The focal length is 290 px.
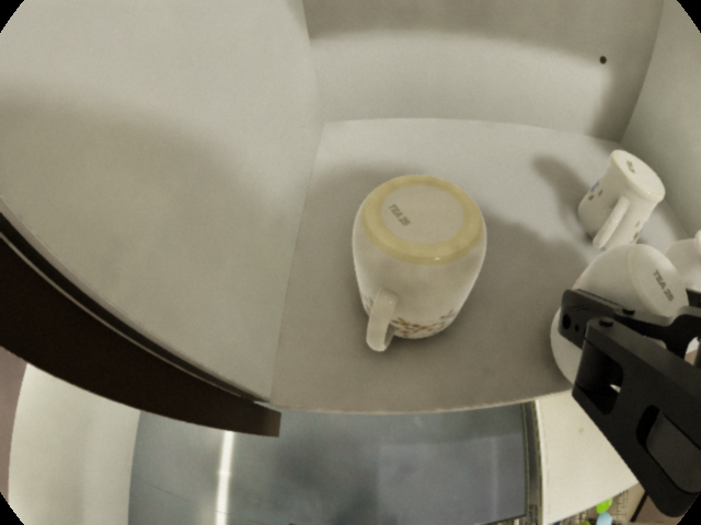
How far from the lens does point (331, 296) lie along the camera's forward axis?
0.175 m

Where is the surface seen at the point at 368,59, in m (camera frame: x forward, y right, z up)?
(0.244, 0.018, 0.207)

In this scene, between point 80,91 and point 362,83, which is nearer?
point 80,91

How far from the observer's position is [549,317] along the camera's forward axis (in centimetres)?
14.9

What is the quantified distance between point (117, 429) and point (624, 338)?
106.7 centimetres

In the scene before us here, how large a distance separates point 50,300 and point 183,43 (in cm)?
8.6

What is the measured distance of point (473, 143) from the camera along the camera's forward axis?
0.852 ft

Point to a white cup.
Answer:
(393, 244)

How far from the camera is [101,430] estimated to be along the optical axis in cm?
51.1

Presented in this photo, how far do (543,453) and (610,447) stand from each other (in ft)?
0.854

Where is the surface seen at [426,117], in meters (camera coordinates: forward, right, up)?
(0.296, 0.088, 0.167)

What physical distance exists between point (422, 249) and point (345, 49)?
0.821ft

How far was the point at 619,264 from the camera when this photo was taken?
8.5 cm

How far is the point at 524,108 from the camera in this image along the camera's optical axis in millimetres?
265

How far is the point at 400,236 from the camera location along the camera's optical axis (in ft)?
0.362

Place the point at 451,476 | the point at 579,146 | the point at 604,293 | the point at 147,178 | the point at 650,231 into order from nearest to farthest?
the point at 147,178
the point at 604,293
the point at 650,231
the point at 579,146
the point at 451,476

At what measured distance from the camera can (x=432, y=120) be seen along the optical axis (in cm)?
29.2

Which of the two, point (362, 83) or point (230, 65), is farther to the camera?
point (362, 83)
